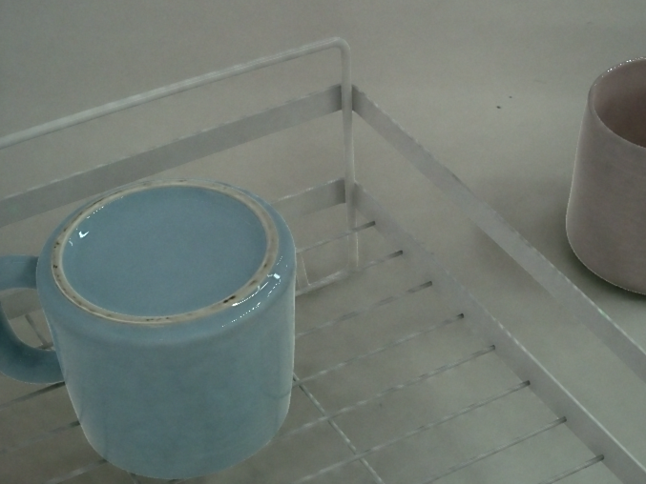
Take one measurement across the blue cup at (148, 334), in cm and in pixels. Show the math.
True size ≈ 12.3 cm
Edges: (148, 181), (148, 477)
Size in pixels = 477 - 181 = 296 px
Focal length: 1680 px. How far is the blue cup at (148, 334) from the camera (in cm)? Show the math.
Distance from the camera = focal length · true size / size in pixels = 1680 · 12.3 / 296 = 69.8 cm
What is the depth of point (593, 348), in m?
0.817
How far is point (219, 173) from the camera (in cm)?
93.7
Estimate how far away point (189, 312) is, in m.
0.640
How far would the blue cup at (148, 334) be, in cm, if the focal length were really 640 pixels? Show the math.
Distance from the camera = focal length · true size / size in pixels = 640 · 12.3 / 296 = 26.6 cm
